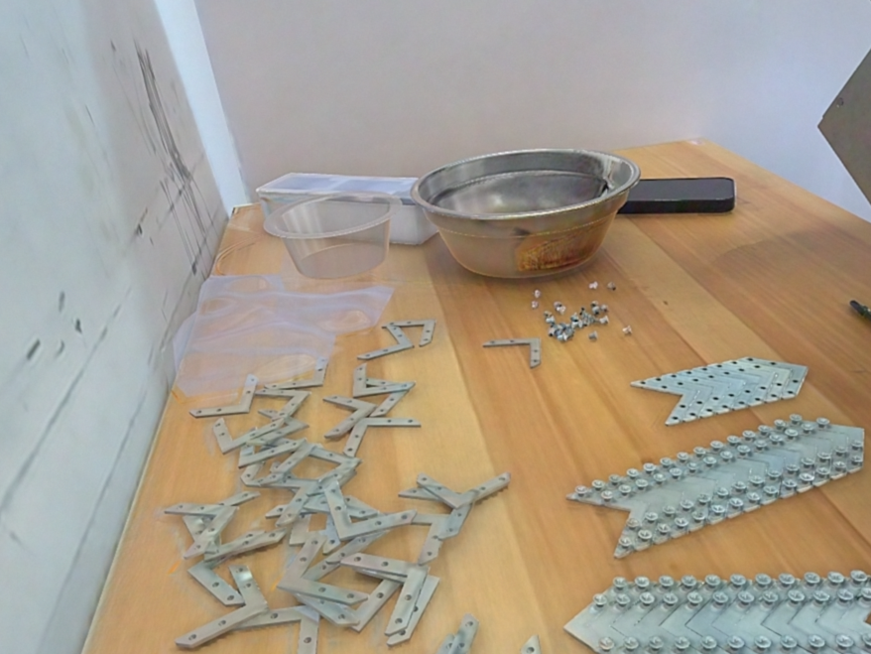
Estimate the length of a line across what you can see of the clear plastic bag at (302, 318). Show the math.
True size ≈ 16.7 cm
Opposite edges: (172, 340), (385, 305)
Size in pixels = √((385 − 172)² + (340 − 305)²) = 216 px
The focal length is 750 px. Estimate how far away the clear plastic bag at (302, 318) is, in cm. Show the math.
Distance from the camera = focal length × true size ÷ size in pixels = 750 × 16.7 ÷ 216 = 58.0 cm
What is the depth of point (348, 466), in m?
0.44
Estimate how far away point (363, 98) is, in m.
0.89
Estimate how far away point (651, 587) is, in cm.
33.8
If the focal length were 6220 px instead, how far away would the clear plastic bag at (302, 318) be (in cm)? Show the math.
Distance from the camera = focal length × true size ÷ size in pixels = 6220 × 16.7 ÷ 216 = 480.9 cm
